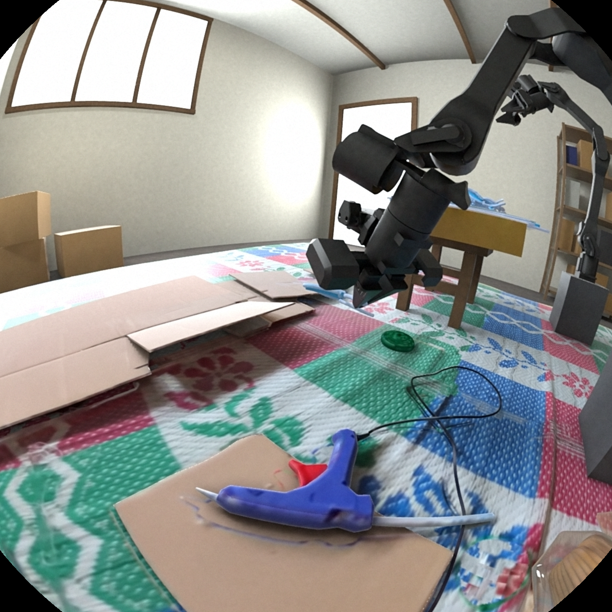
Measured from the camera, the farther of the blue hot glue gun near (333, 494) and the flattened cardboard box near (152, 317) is the flattened cardboard box.
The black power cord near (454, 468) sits 20.0 centimeters from the camera.
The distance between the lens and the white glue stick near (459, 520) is 14.7 centimeters.
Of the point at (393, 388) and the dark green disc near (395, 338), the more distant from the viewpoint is the dark green disc near (395, 338).
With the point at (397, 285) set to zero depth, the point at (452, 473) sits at -12.2 centimeters.
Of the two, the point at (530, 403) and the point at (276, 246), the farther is the point at (276, 246).
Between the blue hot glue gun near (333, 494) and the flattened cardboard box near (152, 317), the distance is 43.0 centimeters.
